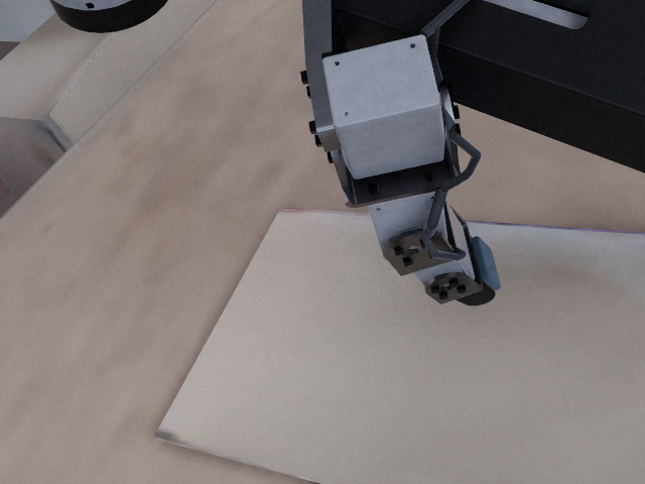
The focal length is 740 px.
**Question:** What distance separates the spot at pixel [557, 386] from the camera, in cm?
**Answer:** 35.6

**Question:** What distance separates the spot at pixel [603, 318] from the camera, in cm?
**Answer:** 37.3

**Question:** What distance separates the spot at pixel [466, 401] from the camera, in cm?
**Answer:** 36.6

**Question:** What distance separates the spot at pixel [470, 36] from the camera, in cm?
**Answer:** 21.7

**Question:** What distance separates the spot at pixel [357, 392] from the camera, in cm?
**Answer:** 39.0

**Question:** What distance separates the spot at pixel [569, 46] from the camera, in cm?
**Answer:** 21.0

**Question:** What is the direct line distance between the spot at pixel [603, 318] and the spot at pixel [357, 392], in cm?
**Answer:** 13.2

**Question:** The spot at pixel [425, 335]: less than 80 centimeters from camera? Write 1 for yes and 0 for no.
**Answer:** 1

